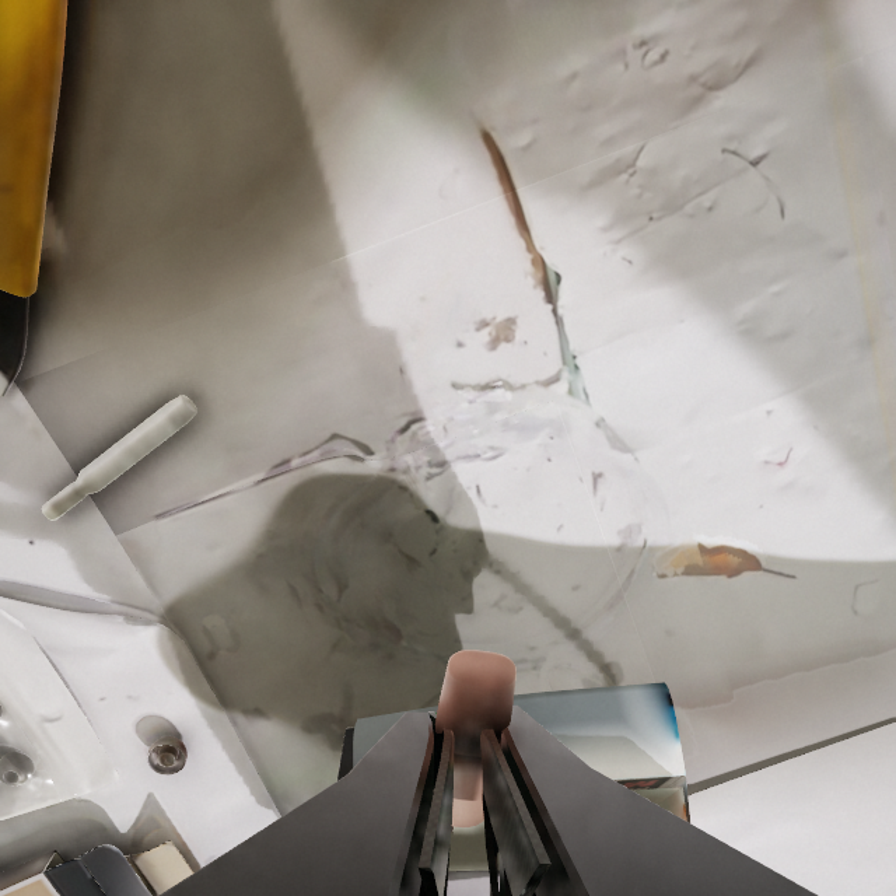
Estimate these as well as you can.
Q1. Please report the distance between the lens and the small grey tube at (156,424).
A1. 28.5 cm

Q2. Is the small grey tube at (156,424) on the gripper's line, within 5 cm? Write 1 for yes and 0 for no.
A2. 0

